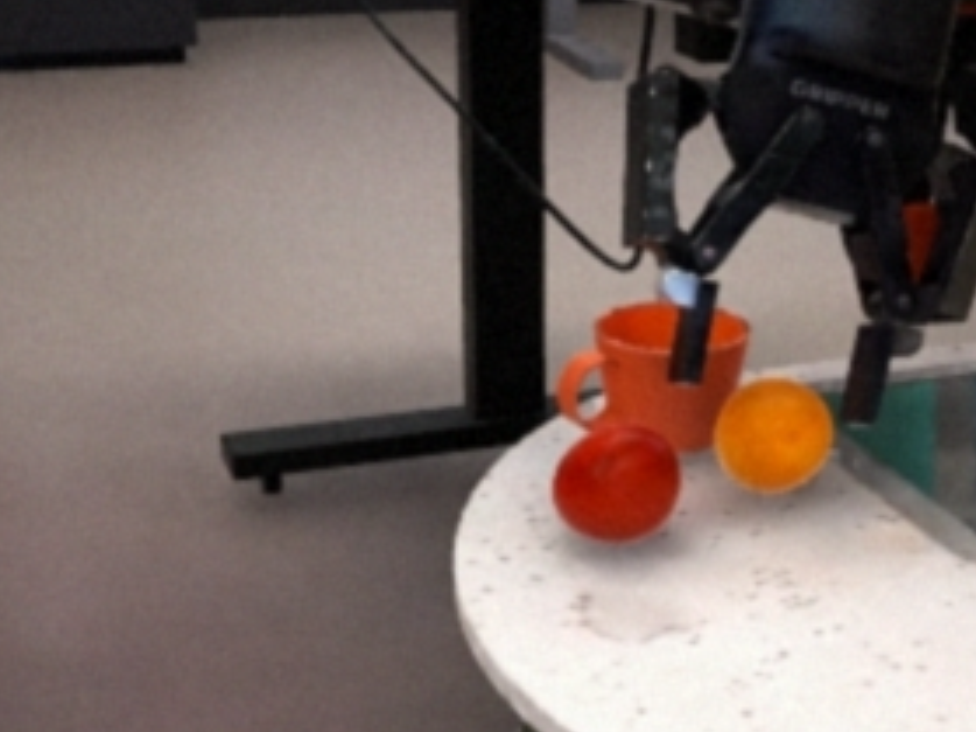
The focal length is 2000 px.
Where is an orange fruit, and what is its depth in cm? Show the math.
Position in the image: (771, 446)
Endpoints: (714, 436), (832, 436)
Span in the image = 832 - 714 = 118 px
Real span: about 4.1 cm
Depth = focal length * real span / span in the image = 2000 * 4.1 / 118 = 69.5 cm
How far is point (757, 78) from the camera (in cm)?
68.8
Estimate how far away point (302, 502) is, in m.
2.059
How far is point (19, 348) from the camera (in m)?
2.459
